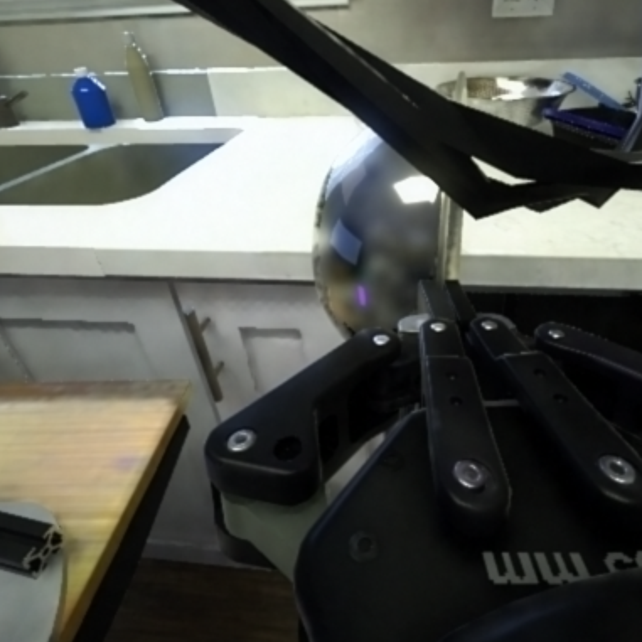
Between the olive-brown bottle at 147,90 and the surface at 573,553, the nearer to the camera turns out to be the surface at 573,553.
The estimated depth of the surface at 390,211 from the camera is 167 mm.
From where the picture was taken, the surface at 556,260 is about 357 mm away.
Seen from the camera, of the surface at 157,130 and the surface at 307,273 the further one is the surface at 157,130.
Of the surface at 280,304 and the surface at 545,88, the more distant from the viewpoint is the surface at 545,88.
